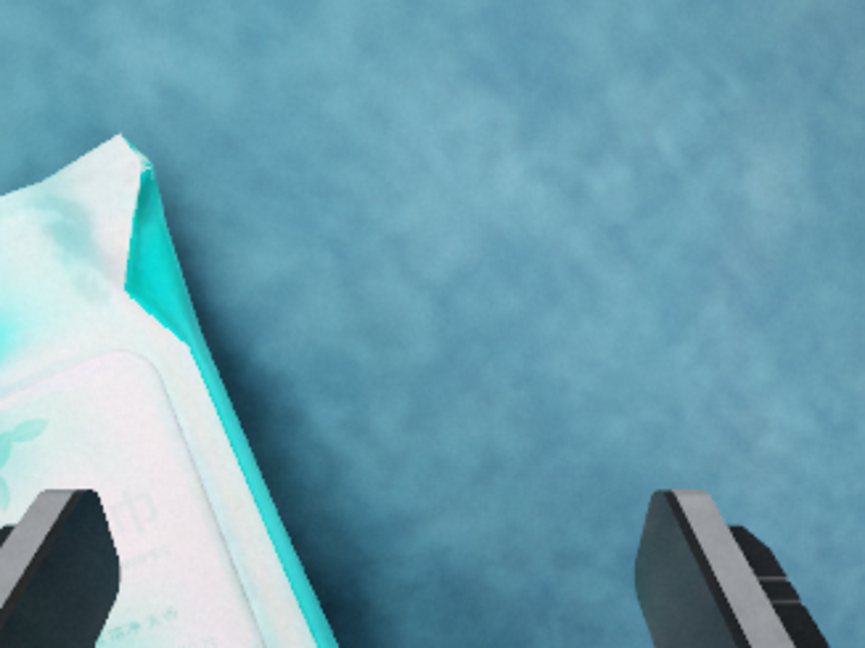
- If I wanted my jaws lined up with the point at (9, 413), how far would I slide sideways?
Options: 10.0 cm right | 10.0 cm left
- 10.0 cm left
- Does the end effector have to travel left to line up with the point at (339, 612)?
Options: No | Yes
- Yes
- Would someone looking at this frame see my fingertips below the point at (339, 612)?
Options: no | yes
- no
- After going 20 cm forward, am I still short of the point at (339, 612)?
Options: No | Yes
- No
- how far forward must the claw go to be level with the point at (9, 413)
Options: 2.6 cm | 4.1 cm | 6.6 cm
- 6.6 cm
